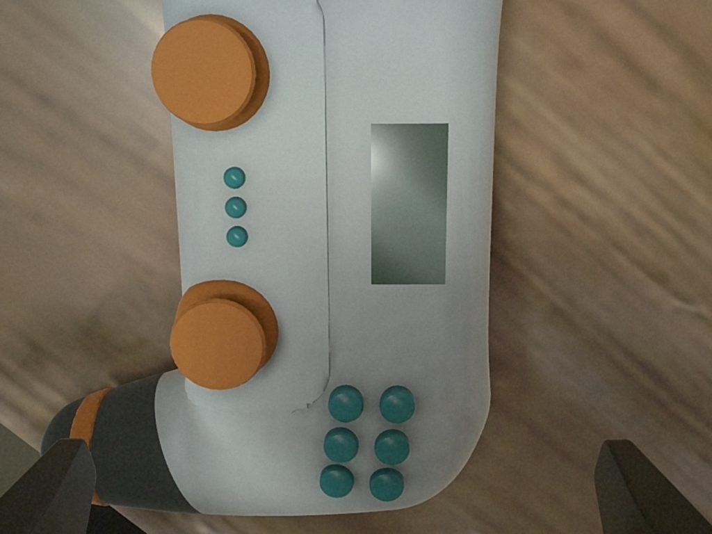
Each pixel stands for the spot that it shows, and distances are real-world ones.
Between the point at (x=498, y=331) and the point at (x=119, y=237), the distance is 10 cm.
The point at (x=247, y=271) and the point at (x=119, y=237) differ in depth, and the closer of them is the point at (x=247, y=271).
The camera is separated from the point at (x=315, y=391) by 15 cm.
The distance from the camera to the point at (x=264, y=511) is 16 cm.
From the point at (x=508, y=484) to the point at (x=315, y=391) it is 8 cm.
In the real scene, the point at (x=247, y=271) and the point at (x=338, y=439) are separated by 4 cm, point to point.
